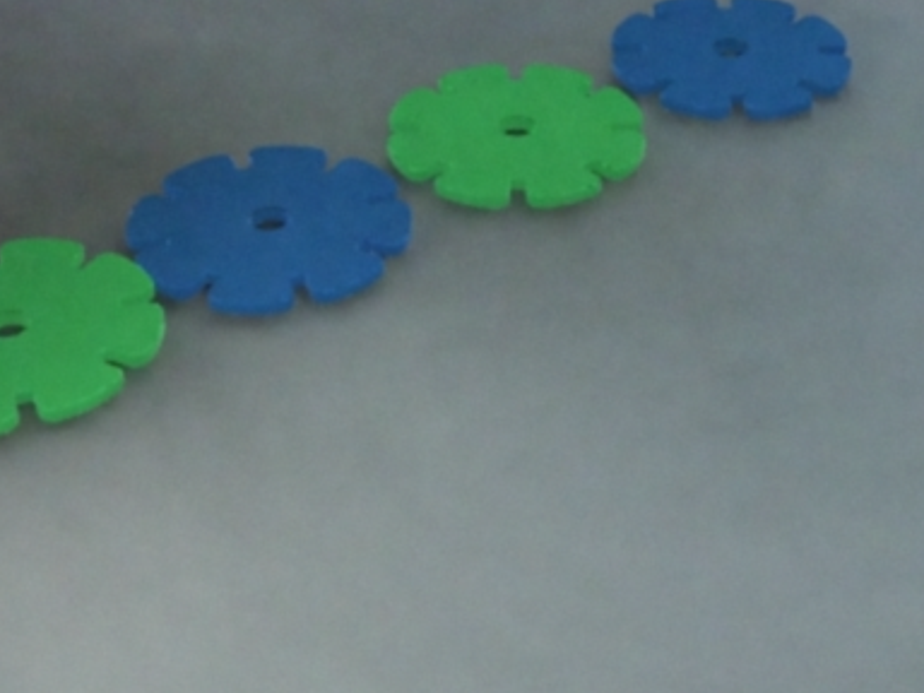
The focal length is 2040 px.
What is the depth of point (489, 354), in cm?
22.3
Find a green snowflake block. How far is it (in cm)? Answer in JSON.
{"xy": [463, 126], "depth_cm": 26.0}
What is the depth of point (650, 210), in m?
0.249
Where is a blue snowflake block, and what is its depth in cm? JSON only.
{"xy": [174, 224], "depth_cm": 23.9}
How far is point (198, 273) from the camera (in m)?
0.231
